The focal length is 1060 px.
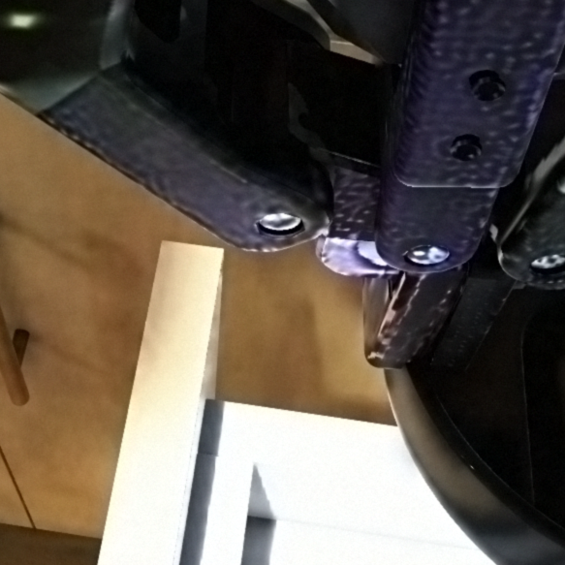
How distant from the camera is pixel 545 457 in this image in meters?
0.181

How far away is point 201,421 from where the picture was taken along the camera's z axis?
0.293 m

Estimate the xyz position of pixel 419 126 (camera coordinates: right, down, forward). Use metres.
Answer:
(0.012, -0.014, 0.095)

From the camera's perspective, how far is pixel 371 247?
135mm

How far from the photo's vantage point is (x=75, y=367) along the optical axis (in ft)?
2.049

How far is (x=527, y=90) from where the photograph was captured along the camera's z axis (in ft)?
0.295

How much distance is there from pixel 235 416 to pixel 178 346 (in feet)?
0.120

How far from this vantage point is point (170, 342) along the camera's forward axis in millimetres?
274

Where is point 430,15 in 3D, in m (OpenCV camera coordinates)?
(0.012, -0.021, 0.083)

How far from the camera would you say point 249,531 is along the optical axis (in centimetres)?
33.7

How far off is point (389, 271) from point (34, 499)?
791 millimetres

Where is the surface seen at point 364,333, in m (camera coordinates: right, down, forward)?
(0.013, 0.008, 0.167)

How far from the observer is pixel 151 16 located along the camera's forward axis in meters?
0.108

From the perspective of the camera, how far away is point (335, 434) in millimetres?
300
